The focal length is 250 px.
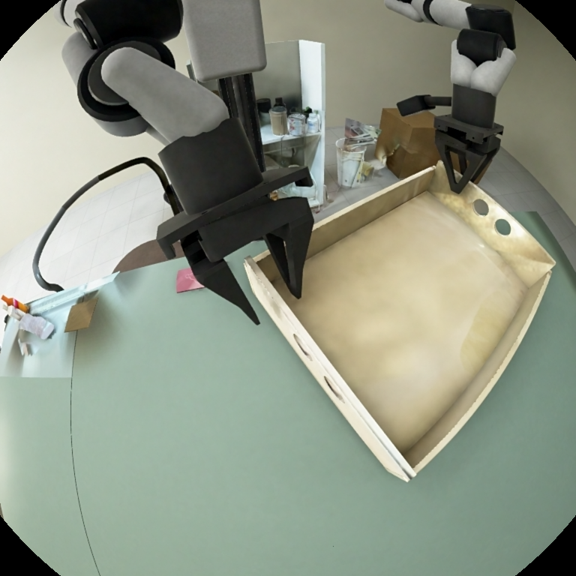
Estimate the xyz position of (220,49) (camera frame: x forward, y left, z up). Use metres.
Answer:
(0.360, 0.147, 0.519)

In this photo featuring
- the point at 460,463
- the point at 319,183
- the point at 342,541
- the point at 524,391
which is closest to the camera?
the point at 342,541

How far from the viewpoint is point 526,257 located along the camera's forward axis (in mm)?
228

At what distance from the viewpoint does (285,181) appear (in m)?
0.14

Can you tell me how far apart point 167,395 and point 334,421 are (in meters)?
0.17

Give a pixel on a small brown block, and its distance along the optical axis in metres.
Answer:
(76, 314), 0.276 metres

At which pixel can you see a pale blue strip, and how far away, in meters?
(94, 286), 0.298 meters

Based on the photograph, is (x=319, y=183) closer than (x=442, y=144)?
No

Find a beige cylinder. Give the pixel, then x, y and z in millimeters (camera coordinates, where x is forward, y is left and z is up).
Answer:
(274, 115), at (905, 59, 738)

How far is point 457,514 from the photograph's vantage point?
5.41 inches

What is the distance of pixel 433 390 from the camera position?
0.655ft

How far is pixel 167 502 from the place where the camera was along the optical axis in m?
0.17

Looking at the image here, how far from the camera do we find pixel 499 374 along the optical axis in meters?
0.16

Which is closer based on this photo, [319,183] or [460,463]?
[460,463]

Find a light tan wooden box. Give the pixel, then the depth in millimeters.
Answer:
[400,367], 214 millimeters

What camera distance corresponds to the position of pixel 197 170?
12.2 cm

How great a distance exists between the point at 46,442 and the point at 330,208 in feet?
5.16

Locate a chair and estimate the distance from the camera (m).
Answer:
[86, 186], 0.588 m

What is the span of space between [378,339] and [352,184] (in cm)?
152.9

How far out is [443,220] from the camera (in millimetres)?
303

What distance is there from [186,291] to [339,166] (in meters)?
1.45

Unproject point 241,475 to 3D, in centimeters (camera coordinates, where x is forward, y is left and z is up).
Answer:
(18.3, 4.2, -17.1)
